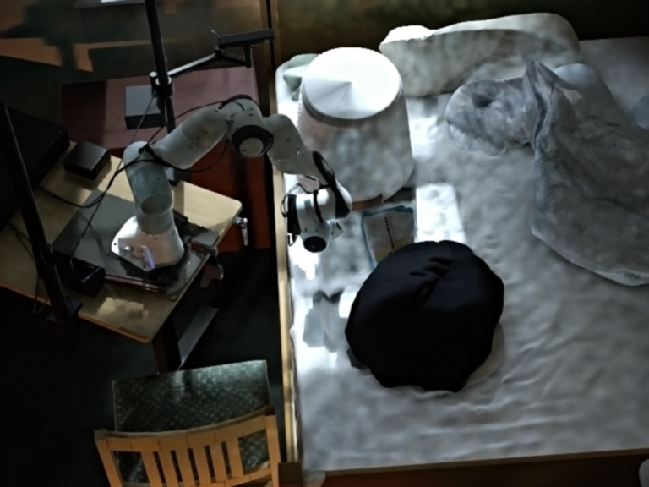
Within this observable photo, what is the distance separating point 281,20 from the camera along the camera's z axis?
206.60 inches

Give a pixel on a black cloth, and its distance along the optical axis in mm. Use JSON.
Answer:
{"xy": [418, 314], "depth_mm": 4247}

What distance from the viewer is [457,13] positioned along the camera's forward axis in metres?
5.270

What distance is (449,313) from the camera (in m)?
4.288

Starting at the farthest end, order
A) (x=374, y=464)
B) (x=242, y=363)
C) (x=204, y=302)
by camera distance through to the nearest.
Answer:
1. (x=204, y=302)
2. (x=242, y=363)
3. (x=374, y=464)

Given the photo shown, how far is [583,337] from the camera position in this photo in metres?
4.333

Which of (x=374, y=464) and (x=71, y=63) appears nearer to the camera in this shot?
(x=374, y=464)

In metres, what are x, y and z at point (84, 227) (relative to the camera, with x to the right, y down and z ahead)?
(-0.752, -0.049, 4.472)

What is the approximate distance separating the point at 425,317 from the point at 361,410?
33.5 cm

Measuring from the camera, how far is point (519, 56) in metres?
4.999

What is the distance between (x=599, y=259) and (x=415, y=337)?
26.35 inches

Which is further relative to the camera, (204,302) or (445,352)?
(204,302)

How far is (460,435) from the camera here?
13.517ft

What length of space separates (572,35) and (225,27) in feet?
4.194

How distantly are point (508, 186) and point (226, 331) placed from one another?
1.188 metres

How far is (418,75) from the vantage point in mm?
4985

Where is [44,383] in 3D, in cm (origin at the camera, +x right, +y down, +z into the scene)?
(-99.7, 49.8, 509.1)

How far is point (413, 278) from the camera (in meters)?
4.329

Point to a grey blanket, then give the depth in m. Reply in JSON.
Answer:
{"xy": [598, 188], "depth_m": 4.555}
